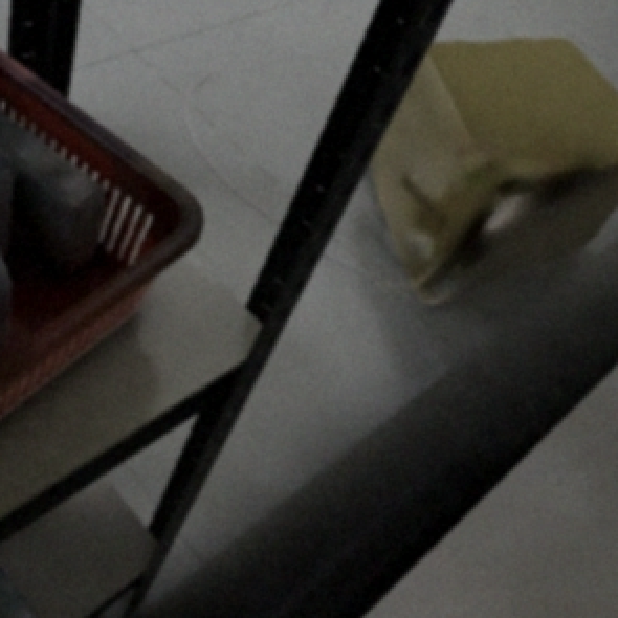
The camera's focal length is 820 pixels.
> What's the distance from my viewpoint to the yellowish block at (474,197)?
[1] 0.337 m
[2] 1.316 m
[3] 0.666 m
[2]
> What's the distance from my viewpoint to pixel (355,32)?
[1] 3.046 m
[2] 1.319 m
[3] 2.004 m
[3]
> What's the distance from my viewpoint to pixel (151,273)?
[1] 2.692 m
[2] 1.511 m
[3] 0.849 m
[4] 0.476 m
[4]
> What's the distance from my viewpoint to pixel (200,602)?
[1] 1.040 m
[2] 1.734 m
[1]
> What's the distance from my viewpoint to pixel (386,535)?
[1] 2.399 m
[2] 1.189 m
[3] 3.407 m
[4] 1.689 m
[2]
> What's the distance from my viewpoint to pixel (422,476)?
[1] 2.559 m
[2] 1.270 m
[2]
